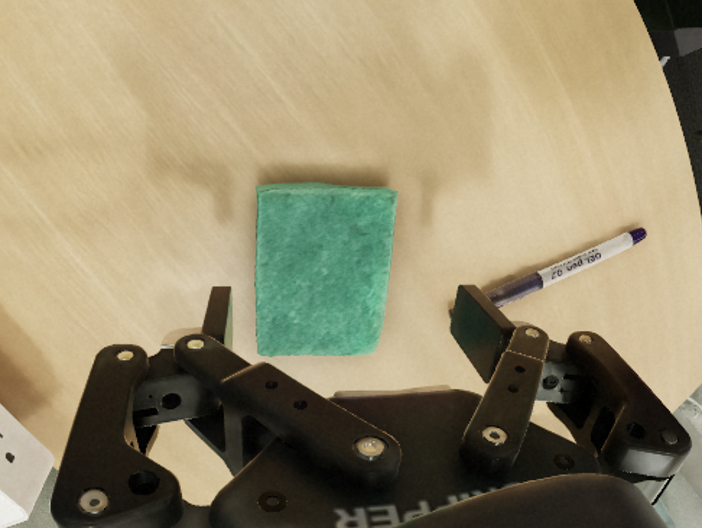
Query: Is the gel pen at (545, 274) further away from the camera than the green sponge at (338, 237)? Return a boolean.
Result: True
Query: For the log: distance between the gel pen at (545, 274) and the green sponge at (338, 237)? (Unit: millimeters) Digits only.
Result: 123
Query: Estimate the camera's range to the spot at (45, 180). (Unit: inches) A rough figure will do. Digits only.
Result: 7
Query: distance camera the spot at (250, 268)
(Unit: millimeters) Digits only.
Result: 207
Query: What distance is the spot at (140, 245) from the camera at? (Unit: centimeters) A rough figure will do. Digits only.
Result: 19
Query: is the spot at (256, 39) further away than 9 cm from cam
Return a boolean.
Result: True
